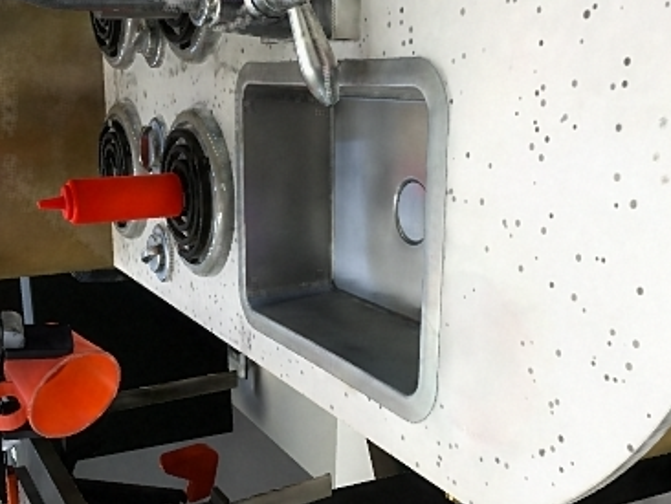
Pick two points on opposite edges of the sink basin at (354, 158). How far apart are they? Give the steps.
Actual size ≈ 18.5 cm
Opposite edges: (341, 60), (341, 381)
Apparent size = 381 − 60 = 321 px
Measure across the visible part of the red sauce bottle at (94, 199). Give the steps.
Actual size ≈ 11.1 cm
Opposite edges: (38, 204), (183, 193)
Apparent size = √((183 − 38)² + (204 − 193)²) = 145 px
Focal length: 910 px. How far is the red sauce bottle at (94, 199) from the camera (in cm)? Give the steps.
Distance from the camera = focal length × actual size / apparent size = 910 × 11.1 / 145 = 69.7 cm
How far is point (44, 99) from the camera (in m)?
0.936
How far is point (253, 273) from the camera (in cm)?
66.7
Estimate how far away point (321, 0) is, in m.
0.483
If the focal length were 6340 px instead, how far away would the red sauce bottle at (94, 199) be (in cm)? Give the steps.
Distance from the camera = focal length × actual size / apparent size = 6340 × 11.1 / 145 = 485.3 cm
